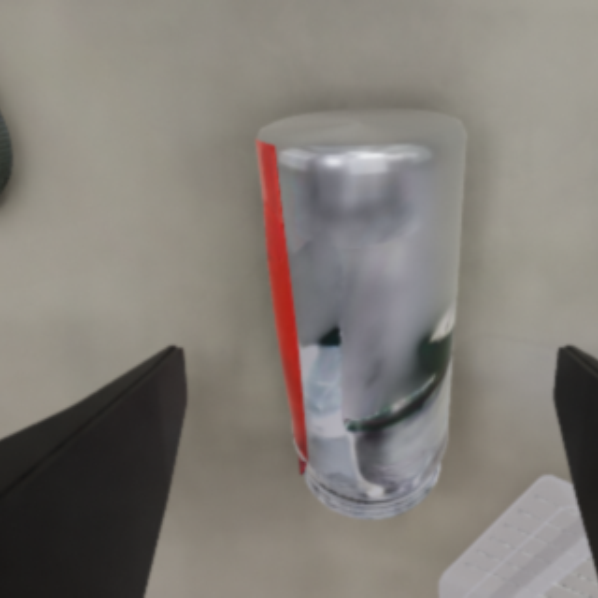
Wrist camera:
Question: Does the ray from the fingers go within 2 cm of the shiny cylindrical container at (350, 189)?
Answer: no

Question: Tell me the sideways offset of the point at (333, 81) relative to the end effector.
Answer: 0.9 cm left

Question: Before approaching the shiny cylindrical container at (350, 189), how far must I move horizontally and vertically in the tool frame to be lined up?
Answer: 0.4 cm left; 3.6 cm up

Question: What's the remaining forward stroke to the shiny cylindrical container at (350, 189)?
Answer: ~1.0 cm

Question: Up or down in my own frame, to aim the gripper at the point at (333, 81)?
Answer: up

